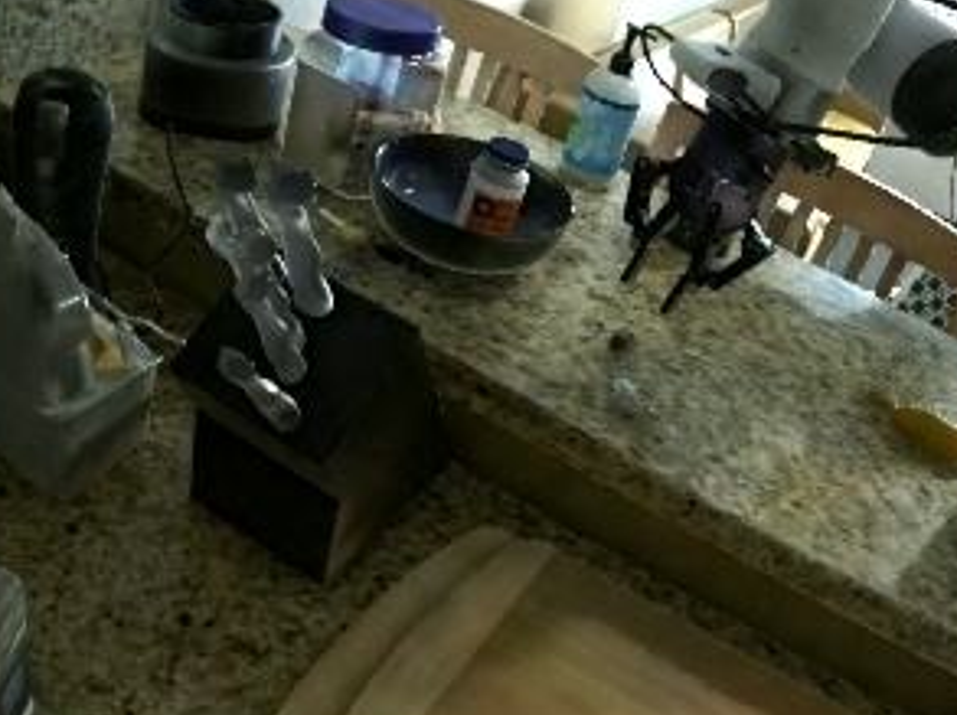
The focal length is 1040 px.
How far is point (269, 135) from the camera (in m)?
1.066
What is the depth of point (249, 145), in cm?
105.2
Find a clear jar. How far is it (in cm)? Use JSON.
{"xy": [328, 96], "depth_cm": 96.3}
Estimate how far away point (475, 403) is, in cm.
81.6
